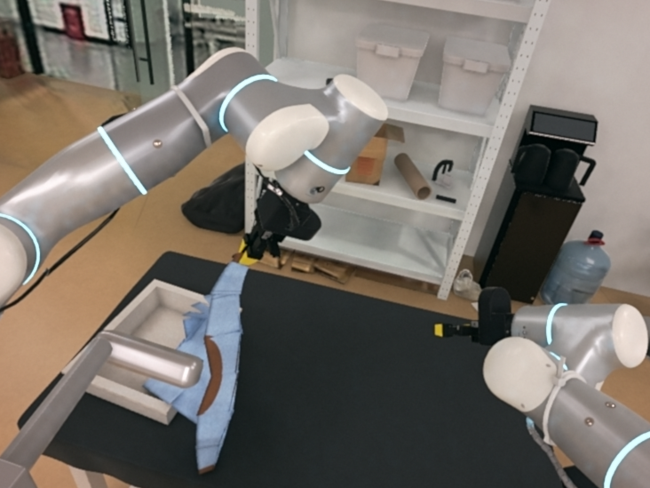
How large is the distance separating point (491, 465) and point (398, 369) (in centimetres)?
31.6

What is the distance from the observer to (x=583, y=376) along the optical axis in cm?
71.8

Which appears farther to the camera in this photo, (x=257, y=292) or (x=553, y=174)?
(x=553, y=174)

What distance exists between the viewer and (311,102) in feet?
2.16

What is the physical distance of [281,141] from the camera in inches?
24.65

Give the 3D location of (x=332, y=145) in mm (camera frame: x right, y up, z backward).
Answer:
(11, 144, -693)

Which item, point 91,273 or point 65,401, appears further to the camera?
point 91,273

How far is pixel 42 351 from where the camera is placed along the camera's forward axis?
211.7 cm

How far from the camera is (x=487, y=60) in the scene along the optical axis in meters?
2.02

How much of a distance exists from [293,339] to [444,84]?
4.593 ft

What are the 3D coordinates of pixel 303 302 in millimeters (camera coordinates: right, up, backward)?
(-67, -179, -1447)

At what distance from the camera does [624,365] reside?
2.380 ft

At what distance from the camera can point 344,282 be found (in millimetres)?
2683

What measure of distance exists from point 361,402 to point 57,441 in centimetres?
69.5

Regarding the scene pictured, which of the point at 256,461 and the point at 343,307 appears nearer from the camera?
the point at 256,461

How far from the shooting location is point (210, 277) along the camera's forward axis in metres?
1.49

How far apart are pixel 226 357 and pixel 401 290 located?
1857 millimetres
